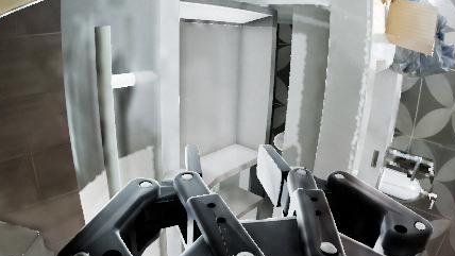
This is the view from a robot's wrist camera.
Query: how much sideways and how much vertical for the gripper to target the box at pixel (411,31)
In centimeters, please.
Result: 35.1 cm to the right; 11.0 cm up
Query: how far is the hand from pixel (157,126) at the finger tips
In centimeters, please.
Result: ~7.2 cm
Query: how far forward must the claw go to be level with the box at pixel (411,31)
In centimeters, please.
Result: ~21.7 cm
Query: What is the lateral distance, with direction, from the gripper tips to pixel (232,96) in centimeters?
Result: 8.0 cm to the right
Query: How much further along its pointing direction must the tool tip go to reach the level of pixel (232,96) in centimeters?
Result: ~40.6 cm
